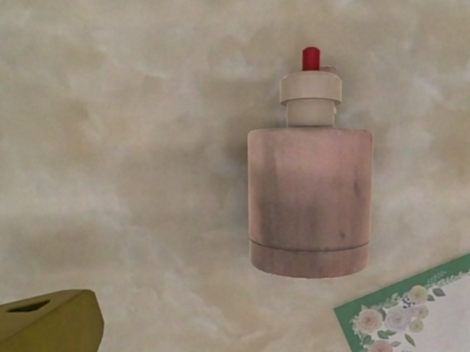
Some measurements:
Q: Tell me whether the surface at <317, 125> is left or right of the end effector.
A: right
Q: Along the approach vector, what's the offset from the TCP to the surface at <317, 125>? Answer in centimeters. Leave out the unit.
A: 8.4
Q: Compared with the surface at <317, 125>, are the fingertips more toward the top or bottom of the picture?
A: bottom
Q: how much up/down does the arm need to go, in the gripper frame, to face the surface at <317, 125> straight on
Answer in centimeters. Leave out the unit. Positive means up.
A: 2.3
